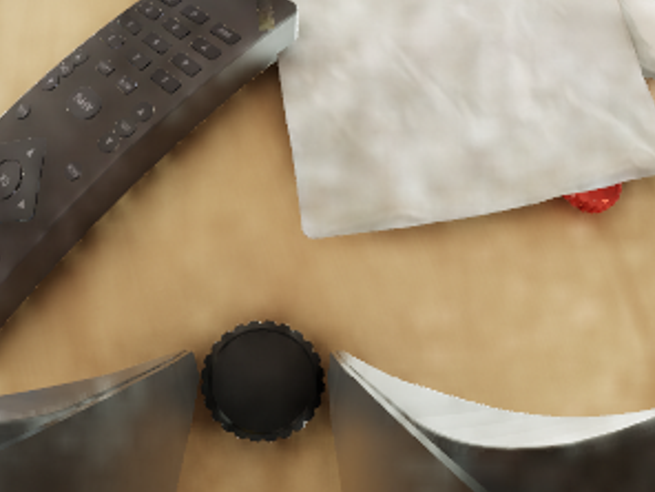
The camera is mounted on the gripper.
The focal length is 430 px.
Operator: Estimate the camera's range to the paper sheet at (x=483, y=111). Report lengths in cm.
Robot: 13.3 centimeters
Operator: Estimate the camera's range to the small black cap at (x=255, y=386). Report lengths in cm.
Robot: 10.5 centimeters
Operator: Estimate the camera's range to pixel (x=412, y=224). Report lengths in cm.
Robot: 12.5 centimeters
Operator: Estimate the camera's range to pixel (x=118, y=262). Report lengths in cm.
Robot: 11.6 centimeters
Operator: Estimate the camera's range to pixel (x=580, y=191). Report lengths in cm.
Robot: 13.1 centimeters
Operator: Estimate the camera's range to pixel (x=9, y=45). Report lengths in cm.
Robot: 13.4 centimeters
